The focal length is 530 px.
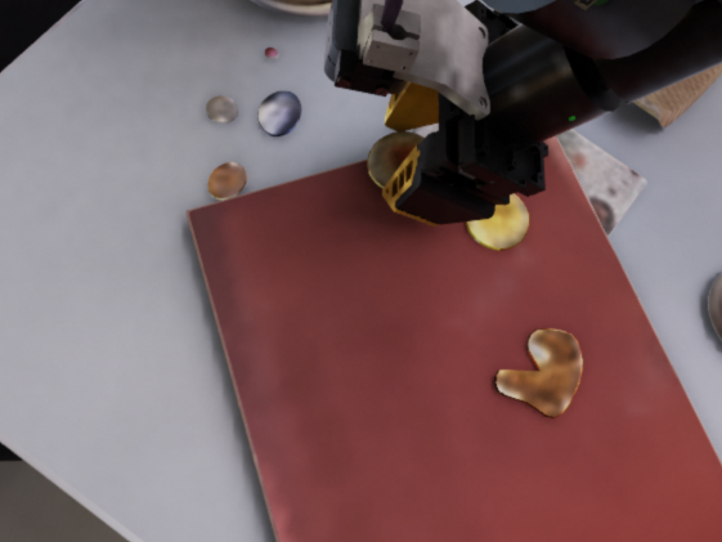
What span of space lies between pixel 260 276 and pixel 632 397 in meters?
0.242

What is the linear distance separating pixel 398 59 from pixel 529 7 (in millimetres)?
65

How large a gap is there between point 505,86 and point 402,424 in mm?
192

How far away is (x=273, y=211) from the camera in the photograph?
0.348 metres

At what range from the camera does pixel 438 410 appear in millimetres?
313

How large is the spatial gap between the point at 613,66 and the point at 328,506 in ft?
0.849

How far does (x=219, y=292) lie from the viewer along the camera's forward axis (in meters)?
0.329

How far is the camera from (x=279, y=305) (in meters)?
0.329

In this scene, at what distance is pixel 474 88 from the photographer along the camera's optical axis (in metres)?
0.248

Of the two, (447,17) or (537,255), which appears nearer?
(447,17)

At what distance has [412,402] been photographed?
0.314m

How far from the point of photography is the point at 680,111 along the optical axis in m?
0.399

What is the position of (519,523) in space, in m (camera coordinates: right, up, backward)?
(0.089, -0.142, -0.296)

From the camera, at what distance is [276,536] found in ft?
0.951

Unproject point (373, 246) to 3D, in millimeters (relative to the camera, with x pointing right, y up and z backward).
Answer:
(8, 16, -344)

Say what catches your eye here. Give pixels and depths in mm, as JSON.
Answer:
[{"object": "amber-brown oval disc", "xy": [222, 188], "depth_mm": 366}, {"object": "small grey-beige disc", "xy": [222, 104], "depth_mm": 388}]

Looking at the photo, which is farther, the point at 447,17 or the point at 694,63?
the point at 447,17

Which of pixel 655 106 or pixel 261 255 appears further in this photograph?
pixel 655 106
